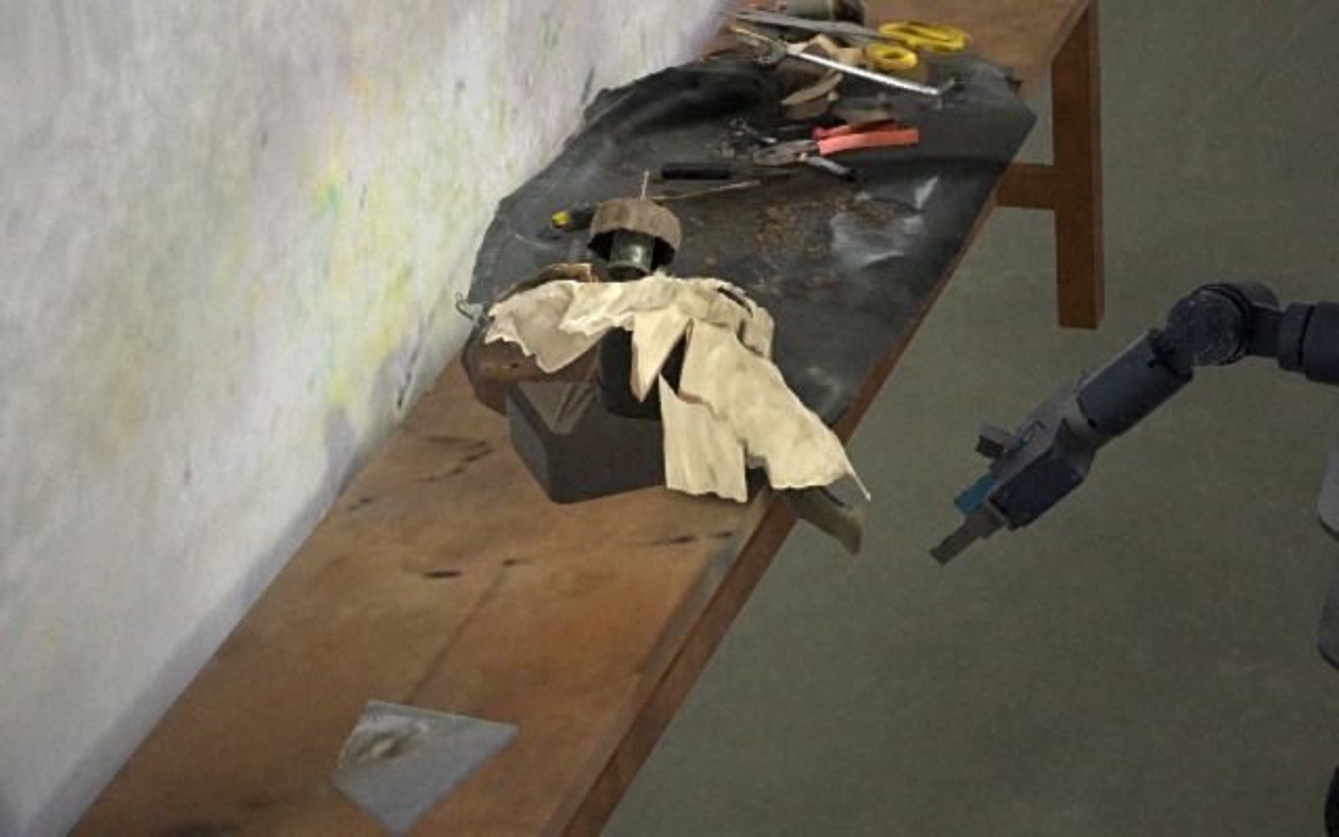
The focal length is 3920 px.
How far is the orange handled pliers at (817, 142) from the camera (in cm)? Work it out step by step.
True size ≈ 16.6 cm
Opposite edges: (753, 153), (897, 130)
Size in pixels = √((897 − 753)² + (153 − 130)²) = 146 px
Distance from the camera = focal length × true size / size in pixels = 3920 × 16.6 / 146 = 445.7 cm
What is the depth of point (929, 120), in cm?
427.3
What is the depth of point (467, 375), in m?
3.797
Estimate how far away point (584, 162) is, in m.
4.182
